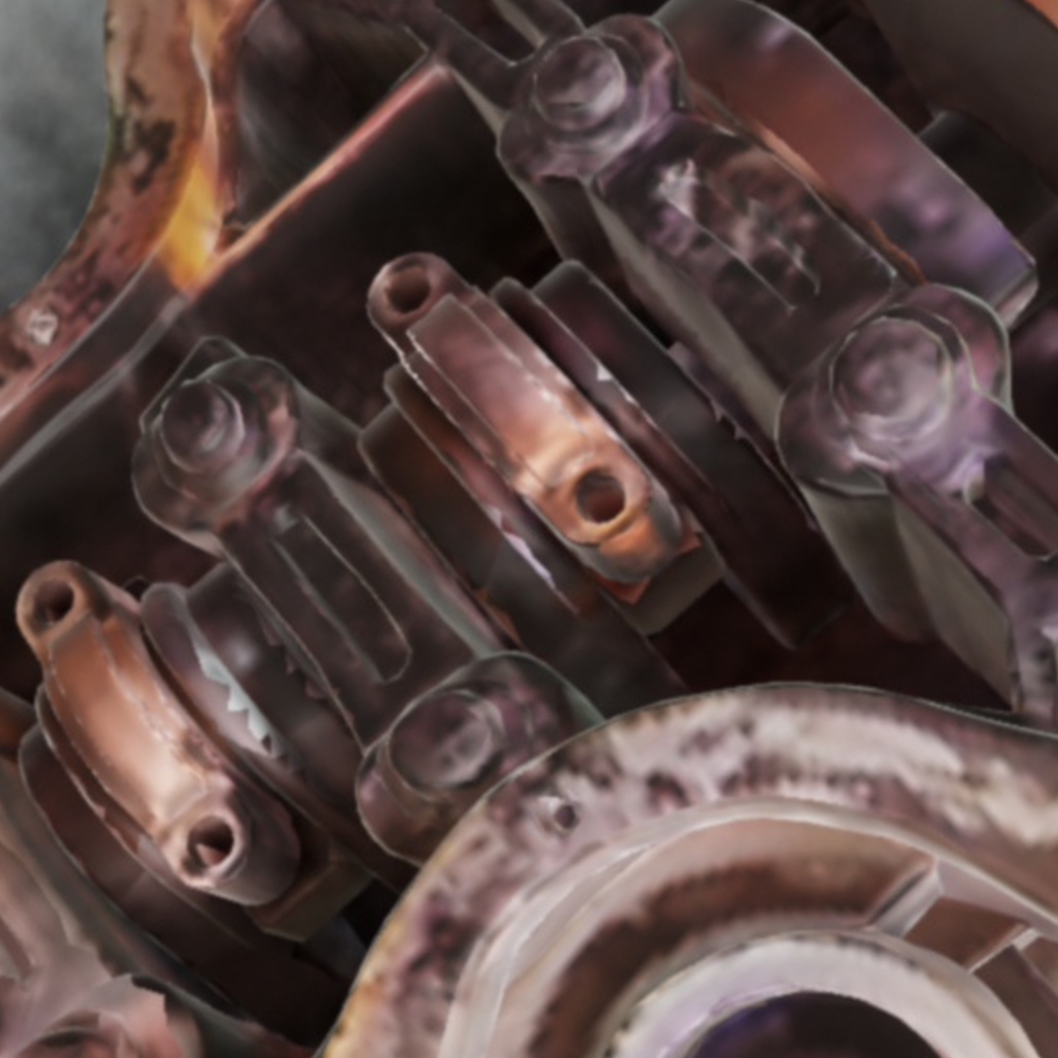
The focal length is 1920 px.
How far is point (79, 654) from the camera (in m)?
0.339
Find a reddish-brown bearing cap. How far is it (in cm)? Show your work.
Position in the image: (450, 352)
Edge pixels: (387, 265), (663, 569)
Size in pixels = √((663 - 387)² + (569 - 265)²) = 411 px
True size ≈ 7.4 cm
Distance = focal length · true size / size in pixels = 1920 · 7.4 / 411 = 34.6 cm
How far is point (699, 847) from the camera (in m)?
0.310
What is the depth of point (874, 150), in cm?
30.6
